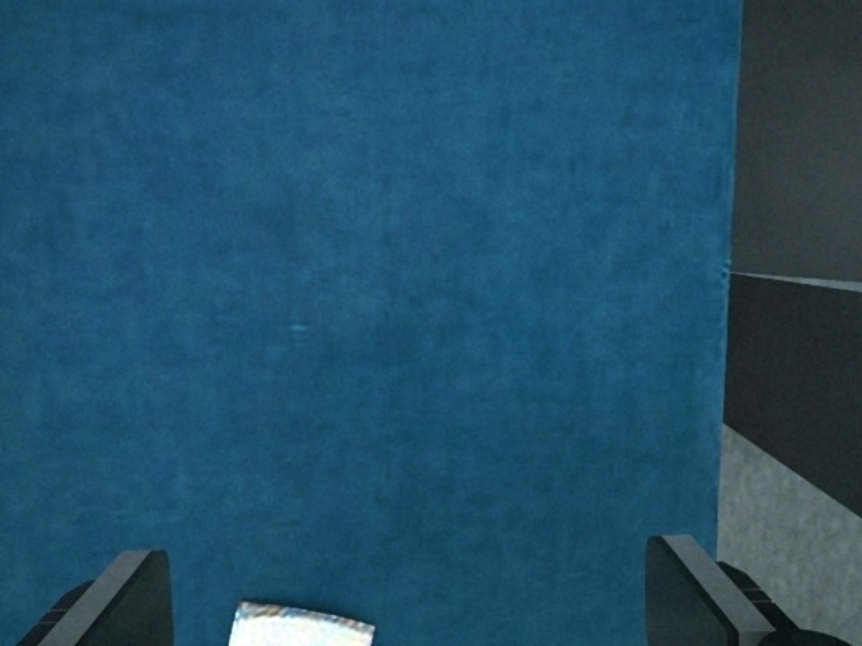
How far left or right, up or down, and forward or back must the fingertips move to reach the spot at (668, 265) in mm? Answer: Right 137 mm, up 45 mm, forward 281 mm.
Where does the spot at (676, 240) sit relative to the end effector, in its frame, along all three axes in mm? Answer: Right 141 mm, up 59 mm, forward 281 mm.
Measure how far the spot at (15, 395) is from the gripper's fingertips. (in mm) Answer: 368 mm.
